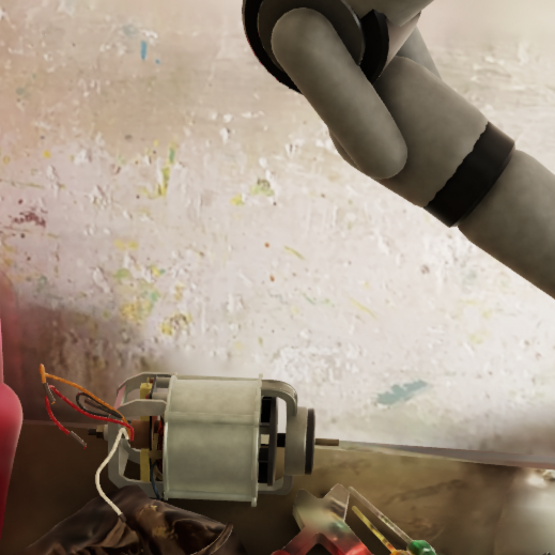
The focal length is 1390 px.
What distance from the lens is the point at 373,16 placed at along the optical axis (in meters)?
0.74

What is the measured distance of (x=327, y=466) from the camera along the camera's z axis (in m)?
1.19

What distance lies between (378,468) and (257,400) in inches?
5.77

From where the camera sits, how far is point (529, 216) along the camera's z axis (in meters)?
0.79

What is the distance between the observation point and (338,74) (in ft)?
2.47

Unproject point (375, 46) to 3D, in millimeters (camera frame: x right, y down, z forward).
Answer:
(53, -125, 756)

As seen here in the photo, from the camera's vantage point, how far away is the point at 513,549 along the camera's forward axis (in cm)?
109.3

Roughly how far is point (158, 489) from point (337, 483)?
15.2cm

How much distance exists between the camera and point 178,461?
1.10 meters

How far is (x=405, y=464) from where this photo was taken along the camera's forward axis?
119.5cm

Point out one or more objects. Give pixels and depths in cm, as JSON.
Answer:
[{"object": "electric motor", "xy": [219, 456], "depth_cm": 110.1}, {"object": "red handled pliers", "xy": [315, 513], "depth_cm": 110.9}]

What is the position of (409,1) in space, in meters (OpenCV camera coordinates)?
(0.070, -0.146, 0.738)

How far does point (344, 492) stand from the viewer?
1141 millimetres

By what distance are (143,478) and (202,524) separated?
0.435 ft

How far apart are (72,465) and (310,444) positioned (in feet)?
0.70
